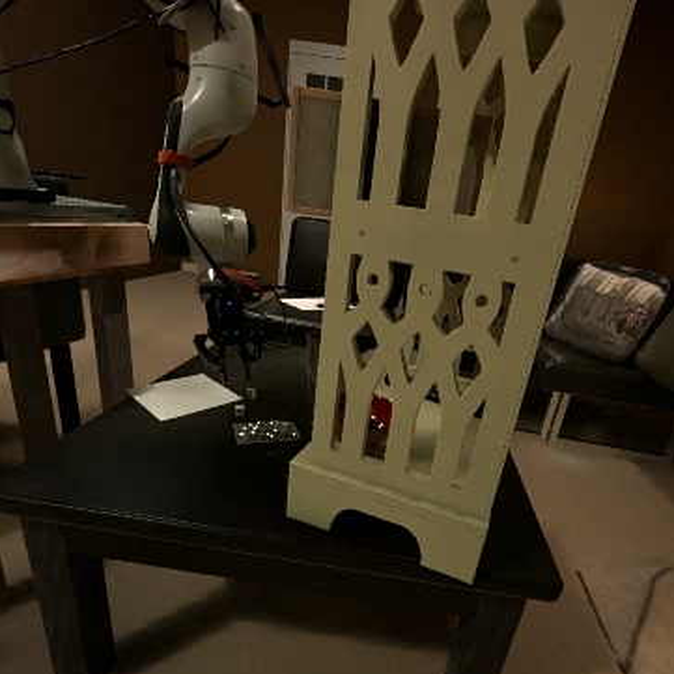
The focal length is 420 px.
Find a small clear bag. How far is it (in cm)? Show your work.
Pixel: (245, 434)
Edges: (235, 434), (294, 429)
Span in the image = sqrt((294 - 235)^2 + (434 - 429)^2) = 59 px
True span: about 10.8 cm
Depth = focal length * true span / span in the image = 420 * 10.8 / 59 = 76.9 cm
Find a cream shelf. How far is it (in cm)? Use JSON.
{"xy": [422, 467], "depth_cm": 58.9}
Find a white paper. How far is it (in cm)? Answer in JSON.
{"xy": [159, 404], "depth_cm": 83.2}
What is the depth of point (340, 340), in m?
0.489
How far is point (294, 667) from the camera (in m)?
0.834
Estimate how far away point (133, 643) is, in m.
0.834
